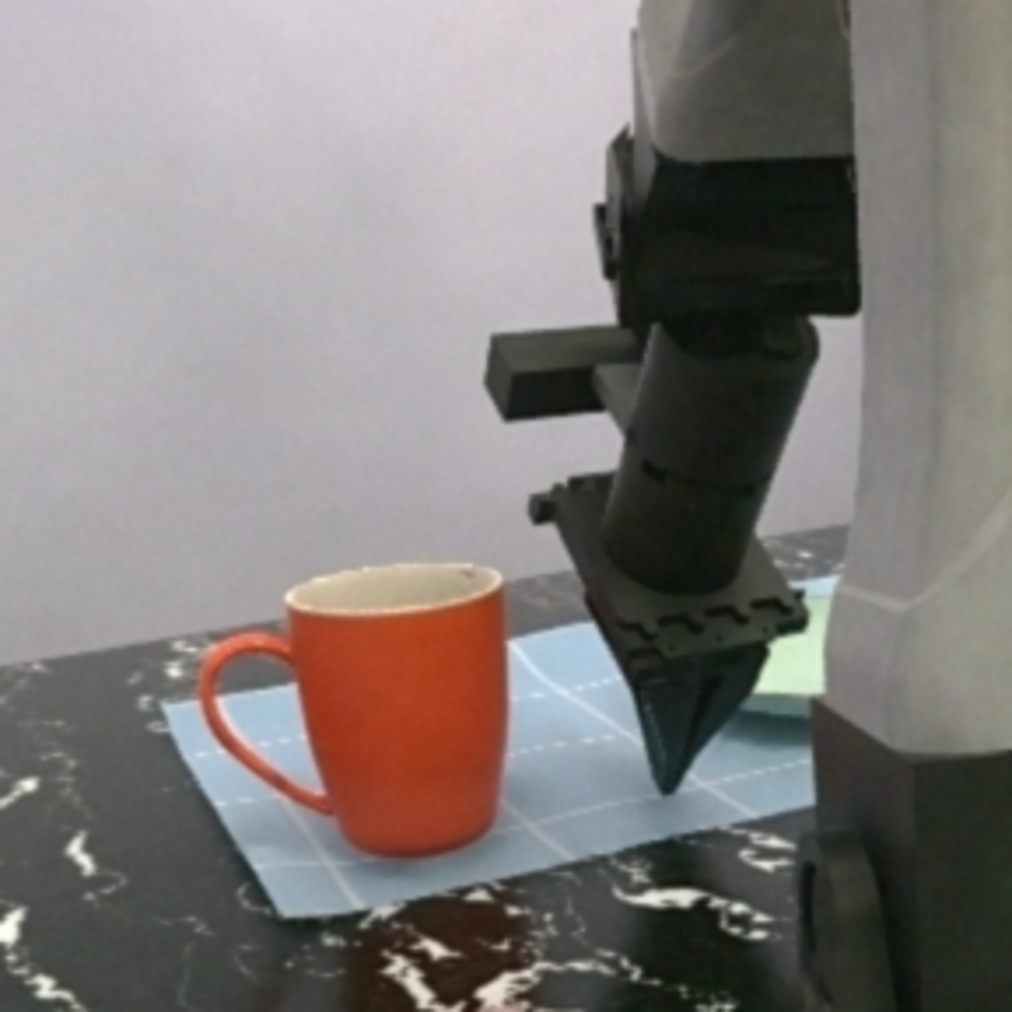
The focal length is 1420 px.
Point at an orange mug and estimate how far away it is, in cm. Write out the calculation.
Location: (397, 789)
Edges: (203, 712), (507, 712)
Span in pixels = 507 − 203 = 304 px
Actual span ≈ 11.3 cm
Distance from the camera = focal length × actual span ÷ span in pixels = 1420 × 11.3 ÷ 304 = 52.8 cm
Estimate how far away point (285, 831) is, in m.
0.582
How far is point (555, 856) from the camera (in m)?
0.553
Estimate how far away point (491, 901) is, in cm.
52.0
